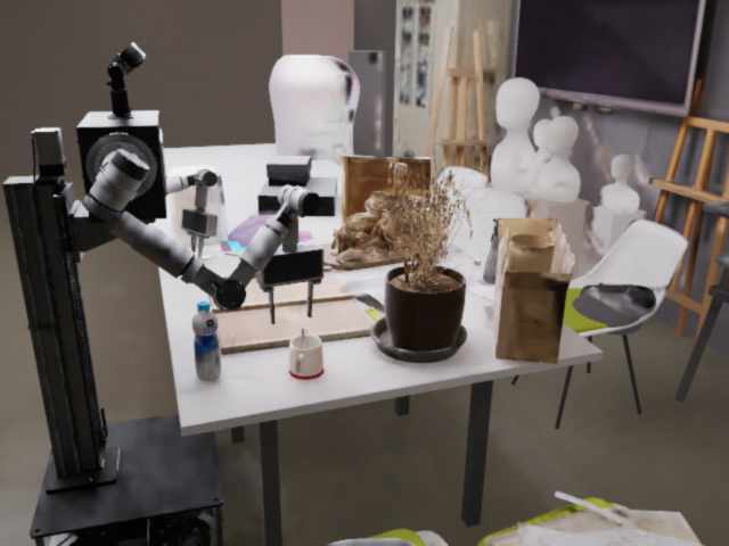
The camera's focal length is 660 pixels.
(1) i need the depth for the cardboard box at pixel (540, 315)
a. 0.70 m b. 1.11 m c. 1.75 m
Solution: c
(2) In this picture, how far from the camera is the mug at pixel (313, 362)?
a. 1.69 m b. 1.04 m
Solution: a
(3) From the camera's point of view, how much farther is the point at (303, 319) than the dark brown plant pot at pixel (431, 292)?
a. 0.15 m b. 0.31 m
Solution: b
(4) How far away does the point at (235, 345) sit from the point where this was shot?
a. 3.64 m b. 7.28 m c. 1.83 m
Solution: c
(5) How far does the camera sit from the plastic drink bottle at pixel (204, 323)?
a. 1.62 m b. 0.56 m c. 0.96 m
Solution: a
(6) I need to know if the point at (549, 281) is closer than 1 m to the camera.
a. No b. Yes
Solution: a
(7) Judging from the image, how far is the dark brown plant pot at pixel (431, 292) from the cardboard box at pixel (540, 315)?
a. 0.45 m b. 0.30 m
Solution: b
(8) How far apart are the mug at pixel (313, 362) and the point at (303, 319) in real space, point to point?
a. 0.36 m b. 0.17 m
Solution: a
